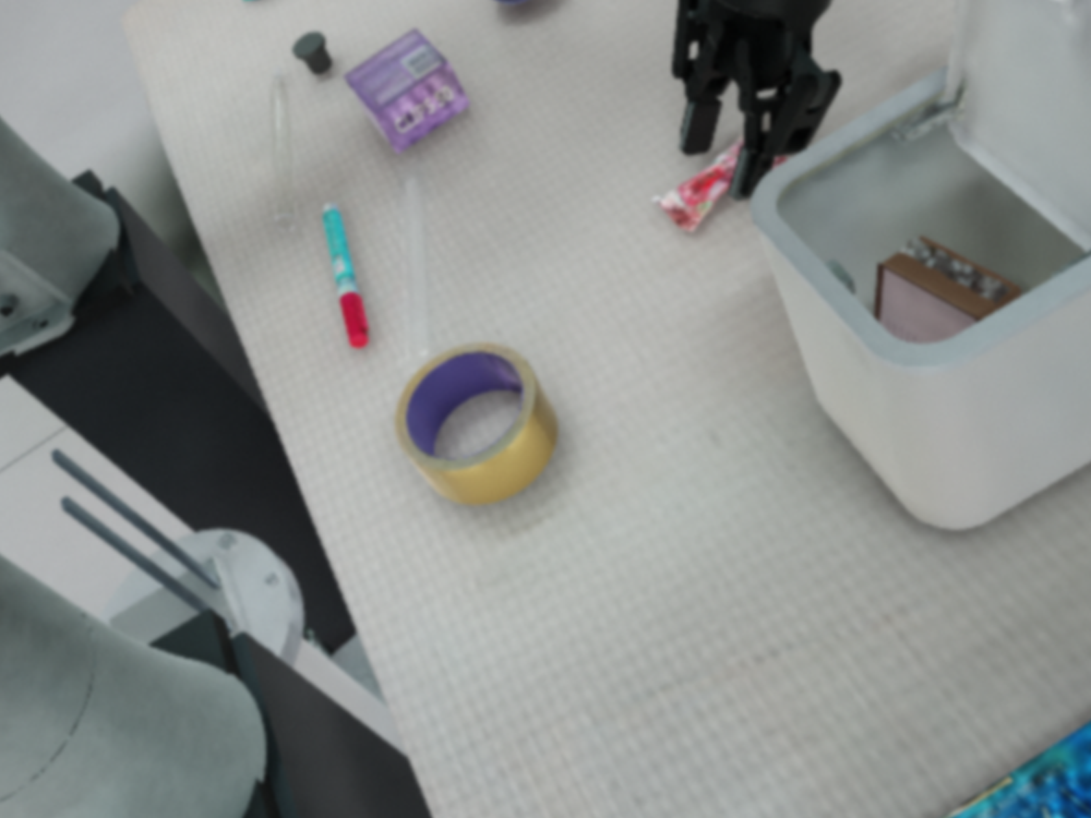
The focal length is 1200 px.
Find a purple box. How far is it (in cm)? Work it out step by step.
Position in the image: (389, 92)
Endpoints: (366, 117), (449, 62)
Apparent size = sqrt((449 - 366)**2 + (117 - 62)**2) = 100 px
True size ~ 8.2 cm
Depth = focal length * true size / apparent size = 1200 * 8.2 / 100 = 98.4 cm
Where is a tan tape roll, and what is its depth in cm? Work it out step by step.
Position in the image: (522, 450)
Endpoints: (429, 362), (528, 485)
Apparent size = sqrt((528 - 429)**2 + (485 - 362)**2) = 158 px
True size ~ 10.0 cm
Depth = focal length * true size / apparent size = 1200 * 10.0 / 158 = 75.9 cm
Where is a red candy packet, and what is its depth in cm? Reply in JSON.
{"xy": [716, 177], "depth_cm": 78.4}
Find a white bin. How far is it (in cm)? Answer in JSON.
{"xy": [1078, 147], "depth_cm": 49.9}
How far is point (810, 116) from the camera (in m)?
0.702
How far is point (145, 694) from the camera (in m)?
0.608
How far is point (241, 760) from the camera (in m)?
0.659
